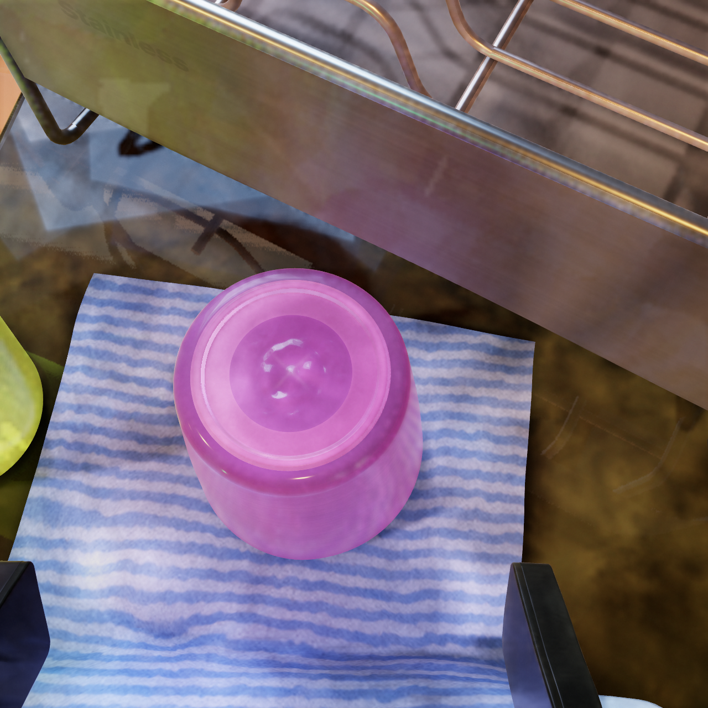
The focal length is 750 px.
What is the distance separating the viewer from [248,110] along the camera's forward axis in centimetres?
18.5

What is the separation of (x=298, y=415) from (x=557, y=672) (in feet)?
0.271

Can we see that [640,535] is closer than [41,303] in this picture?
Yes

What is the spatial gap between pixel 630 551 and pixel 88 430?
0.598 feet

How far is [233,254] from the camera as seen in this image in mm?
276

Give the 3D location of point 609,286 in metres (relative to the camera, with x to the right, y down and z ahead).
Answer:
(0.059, -0.016, 0.172)

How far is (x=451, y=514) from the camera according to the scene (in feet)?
0.783

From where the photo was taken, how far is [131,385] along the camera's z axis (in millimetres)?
255

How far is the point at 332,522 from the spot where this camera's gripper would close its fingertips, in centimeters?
4.7

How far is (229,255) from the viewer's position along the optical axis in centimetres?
27.6

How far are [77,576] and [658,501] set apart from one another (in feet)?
0.619

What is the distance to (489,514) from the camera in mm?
239

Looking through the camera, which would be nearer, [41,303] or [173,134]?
[173,134]

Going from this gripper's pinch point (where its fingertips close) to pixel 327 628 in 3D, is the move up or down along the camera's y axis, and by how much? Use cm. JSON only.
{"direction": "down", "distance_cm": 4.3}

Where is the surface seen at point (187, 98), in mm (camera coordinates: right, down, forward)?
(-43, -67, 195)

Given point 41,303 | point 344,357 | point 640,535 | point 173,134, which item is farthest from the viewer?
point 41,303

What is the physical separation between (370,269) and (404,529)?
0.095 meters

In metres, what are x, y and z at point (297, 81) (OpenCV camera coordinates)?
(-0.012, -0.060, 0.163)

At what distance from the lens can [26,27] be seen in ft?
0.678

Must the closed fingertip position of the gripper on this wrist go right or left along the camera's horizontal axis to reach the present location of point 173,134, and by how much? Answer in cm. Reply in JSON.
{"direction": "left", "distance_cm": 3.7}

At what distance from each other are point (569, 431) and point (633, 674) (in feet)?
0.253

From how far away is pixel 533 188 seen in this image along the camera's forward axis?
154 mm

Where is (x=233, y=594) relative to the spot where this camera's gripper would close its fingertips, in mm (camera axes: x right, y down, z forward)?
(-23, 35, 84)

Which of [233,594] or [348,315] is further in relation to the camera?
[233,594]

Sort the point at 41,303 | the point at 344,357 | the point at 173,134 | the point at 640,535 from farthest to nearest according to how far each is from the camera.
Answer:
the point at 41,303
the point at 640,535
the point at 173,134
the point at 344,357

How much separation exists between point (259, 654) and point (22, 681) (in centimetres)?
10.1

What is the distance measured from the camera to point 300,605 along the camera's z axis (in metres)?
0.230
